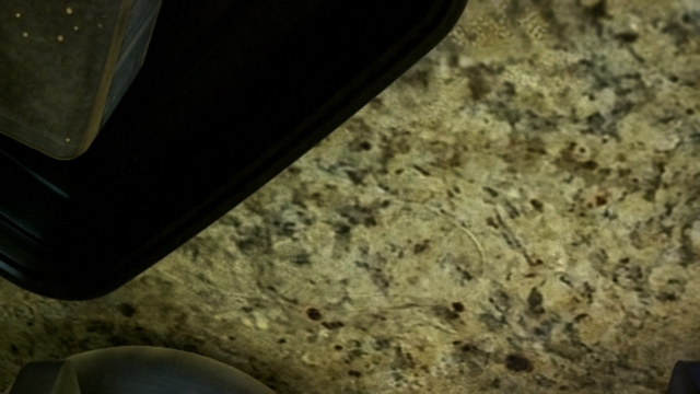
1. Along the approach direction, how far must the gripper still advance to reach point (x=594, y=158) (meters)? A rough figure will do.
0.16m
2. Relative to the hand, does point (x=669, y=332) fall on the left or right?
right
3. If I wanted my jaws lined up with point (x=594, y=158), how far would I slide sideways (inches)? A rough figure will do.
right: 3in
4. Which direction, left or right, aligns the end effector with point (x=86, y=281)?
left
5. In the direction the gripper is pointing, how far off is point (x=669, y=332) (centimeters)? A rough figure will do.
15cm
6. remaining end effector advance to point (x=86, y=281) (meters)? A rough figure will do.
0.15m
